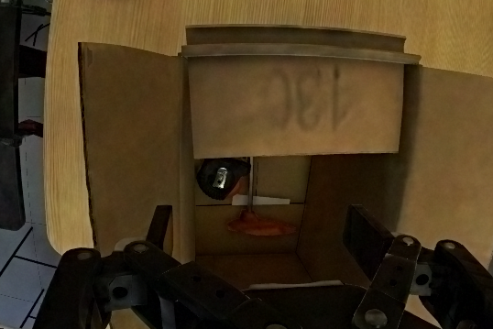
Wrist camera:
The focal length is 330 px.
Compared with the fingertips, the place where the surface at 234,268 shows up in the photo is lower.
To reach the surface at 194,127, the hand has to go left.
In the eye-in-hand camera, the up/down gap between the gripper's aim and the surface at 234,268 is 10 inches down.
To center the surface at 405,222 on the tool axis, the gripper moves 6 inches to the right and 2 inches down.
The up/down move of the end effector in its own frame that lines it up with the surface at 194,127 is 1 inch up.
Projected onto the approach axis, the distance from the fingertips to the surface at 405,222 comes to 3 inches.
